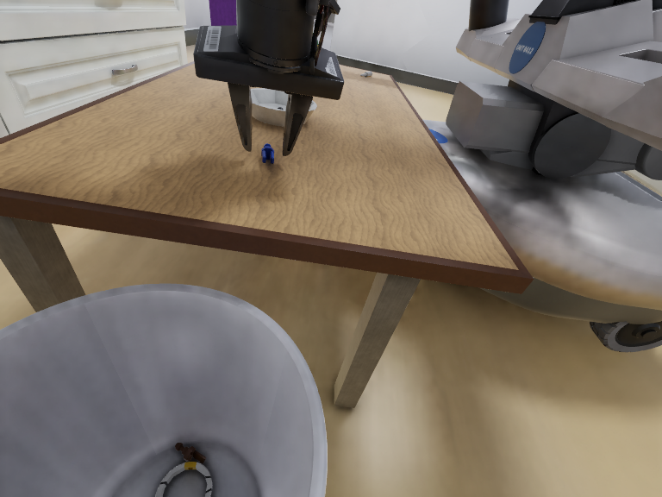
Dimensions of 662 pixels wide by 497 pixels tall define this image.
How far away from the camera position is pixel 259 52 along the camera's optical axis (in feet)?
0.701

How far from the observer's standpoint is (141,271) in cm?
55.1

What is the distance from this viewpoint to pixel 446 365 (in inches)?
20.21

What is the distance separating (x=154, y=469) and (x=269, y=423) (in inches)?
6.93

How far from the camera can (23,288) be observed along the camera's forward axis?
289mm

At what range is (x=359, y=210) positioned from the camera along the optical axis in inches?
11.01

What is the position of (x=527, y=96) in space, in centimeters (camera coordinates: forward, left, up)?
(54.9, -35.5, 27.4)

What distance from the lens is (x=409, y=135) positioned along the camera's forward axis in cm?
48.3

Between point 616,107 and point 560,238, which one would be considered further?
point 560,238

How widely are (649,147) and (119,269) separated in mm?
947

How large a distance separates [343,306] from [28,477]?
16.95 inches

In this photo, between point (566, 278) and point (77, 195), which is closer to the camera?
point (77, 195)

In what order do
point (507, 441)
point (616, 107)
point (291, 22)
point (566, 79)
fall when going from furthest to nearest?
point (507, 441) > point (566, 79) > point (616, 107) > point (291, 22)

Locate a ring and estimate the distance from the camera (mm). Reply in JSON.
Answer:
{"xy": [183, 467], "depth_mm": 331}

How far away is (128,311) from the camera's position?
236 millimetres

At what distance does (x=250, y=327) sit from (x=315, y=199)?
0.124 meters

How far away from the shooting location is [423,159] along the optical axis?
0.413 meters

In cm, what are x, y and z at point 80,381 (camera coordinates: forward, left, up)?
(24.0, 19.8, -10.5)
